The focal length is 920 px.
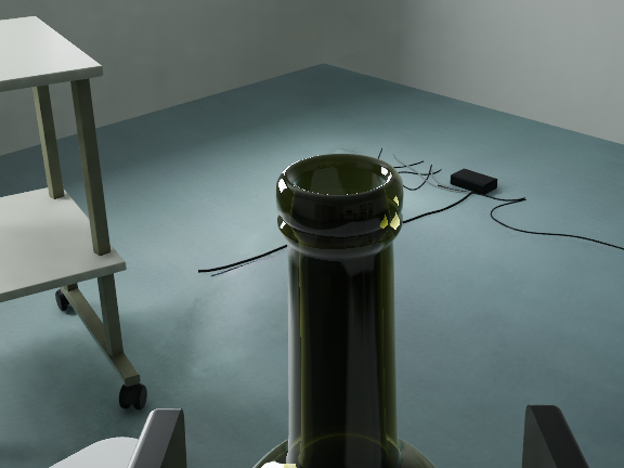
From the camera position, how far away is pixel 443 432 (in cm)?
204.5

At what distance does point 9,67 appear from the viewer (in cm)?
182.3

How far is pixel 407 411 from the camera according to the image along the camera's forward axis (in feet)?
6.95

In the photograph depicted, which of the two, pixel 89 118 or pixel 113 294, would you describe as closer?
pixel 89 118

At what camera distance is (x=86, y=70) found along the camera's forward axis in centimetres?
181.7

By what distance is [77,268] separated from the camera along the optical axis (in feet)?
6.57

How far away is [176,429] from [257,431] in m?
1.94

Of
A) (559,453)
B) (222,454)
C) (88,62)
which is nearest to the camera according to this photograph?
(559,453)

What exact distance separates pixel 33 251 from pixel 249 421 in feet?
2.03

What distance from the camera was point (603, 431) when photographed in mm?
2037

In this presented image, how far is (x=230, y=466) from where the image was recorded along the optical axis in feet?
6.43

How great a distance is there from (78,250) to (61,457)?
1.483ft

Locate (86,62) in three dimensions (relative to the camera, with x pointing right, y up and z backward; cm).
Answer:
(-45.2, 34.4, -185.2)

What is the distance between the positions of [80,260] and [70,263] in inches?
0.91

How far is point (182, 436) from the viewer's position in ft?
0.59

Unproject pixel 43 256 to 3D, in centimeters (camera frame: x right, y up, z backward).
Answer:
(-59.5, -4.9, -205.4)

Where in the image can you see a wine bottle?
(347, 311)

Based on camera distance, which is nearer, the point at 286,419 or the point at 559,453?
the point at 559,453
